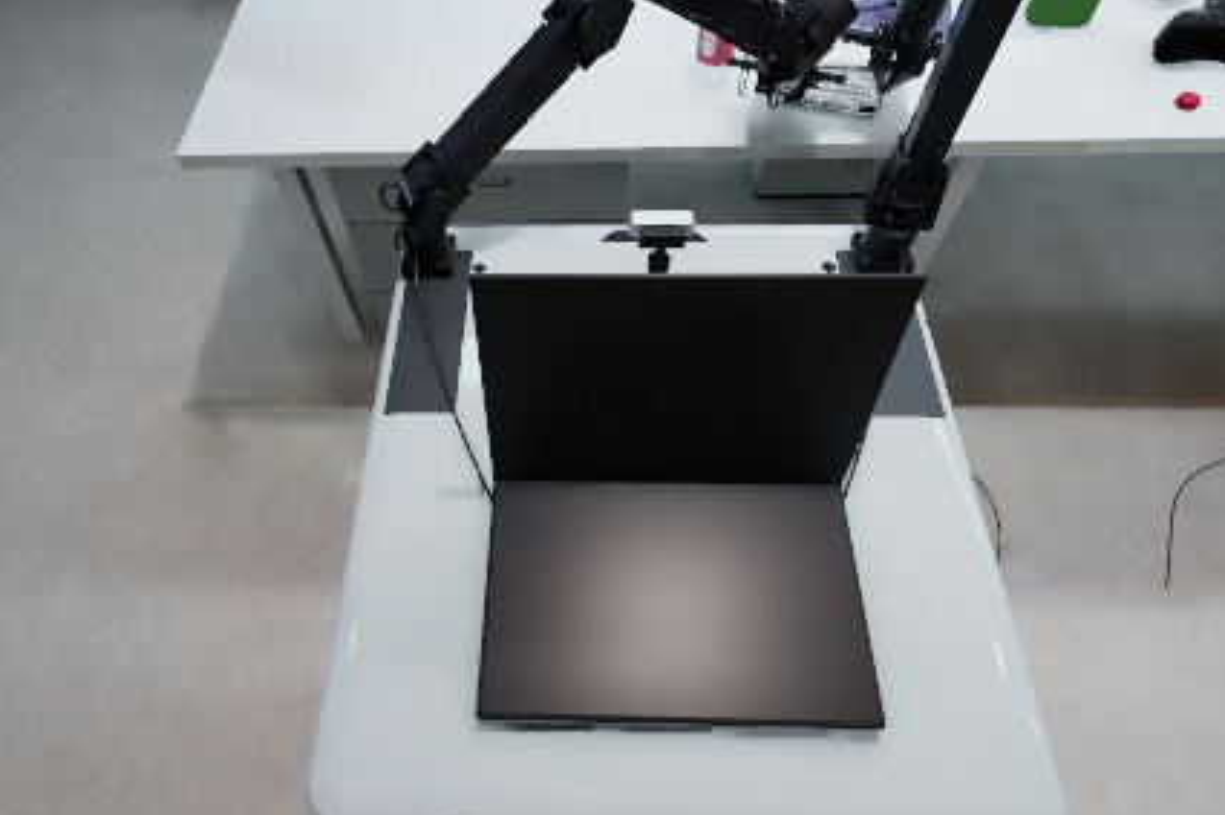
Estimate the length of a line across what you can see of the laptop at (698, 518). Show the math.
Physical size ≈ 40.5 cm
Endpoints: (698, 273), (698, 725)
Apparent size = 725 - 273 = 452 px
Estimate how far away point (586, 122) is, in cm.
111.1
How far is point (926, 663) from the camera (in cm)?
68.8
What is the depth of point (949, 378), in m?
1.758
